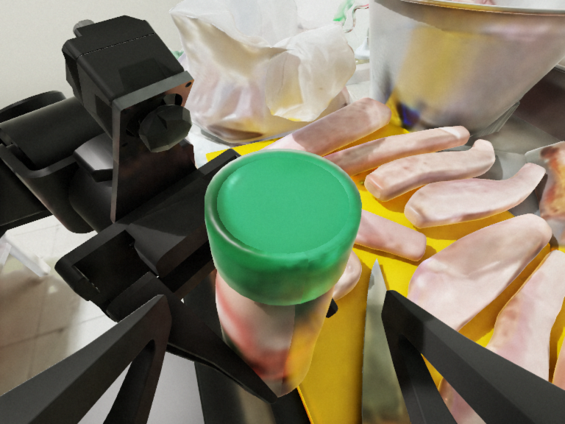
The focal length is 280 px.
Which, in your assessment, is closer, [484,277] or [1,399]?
[1,399]

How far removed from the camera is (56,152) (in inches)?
5.91

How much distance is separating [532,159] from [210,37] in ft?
1.555

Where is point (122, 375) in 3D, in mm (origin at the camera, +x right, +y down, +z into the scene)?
(-461, 472, 819)

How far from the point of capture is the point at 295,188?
0.252ft

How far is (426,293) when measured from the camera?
0.248 m

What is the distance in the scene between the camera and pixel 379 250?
1.003ft

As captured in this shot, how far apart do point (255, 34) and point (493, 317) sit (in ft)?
1.510

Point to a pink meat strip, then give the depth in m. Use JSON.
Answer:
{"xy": [467, 165], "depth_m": 0.361}

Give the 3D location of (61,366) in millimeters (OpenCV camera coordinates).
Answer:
(-49, 34, 63)

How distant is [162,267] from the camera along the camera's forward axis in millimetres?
127

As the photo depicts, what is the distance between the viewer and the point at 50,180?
0.139 m

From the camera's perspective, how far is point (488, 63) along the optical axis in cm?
34.6

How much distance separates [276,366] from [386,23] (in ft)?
1.450

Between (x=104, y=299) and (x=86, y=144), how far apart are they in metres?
0.079

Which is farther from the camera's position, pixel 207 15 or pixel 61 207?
pixel 207 15

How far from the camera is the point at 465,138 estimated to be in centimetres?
40.1

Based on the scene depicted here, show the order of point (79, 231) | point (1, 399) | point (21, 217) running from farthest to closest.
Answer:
1. point (21, 217)
2. point (79, 231)
3. point (1, 399)

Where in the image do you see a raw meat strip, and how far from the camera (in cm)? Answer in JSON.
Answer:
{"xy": [446, 199], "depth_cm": 30.5}
